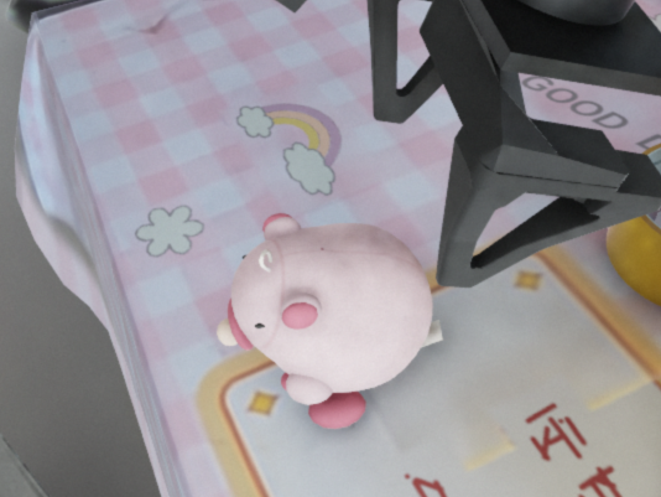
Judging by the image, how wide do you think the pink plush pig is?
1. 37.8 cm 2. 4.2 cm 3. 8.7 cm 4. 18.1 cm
3
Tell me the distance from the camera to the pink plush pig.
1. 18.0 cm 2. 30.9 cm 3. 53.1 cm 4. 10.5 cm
2
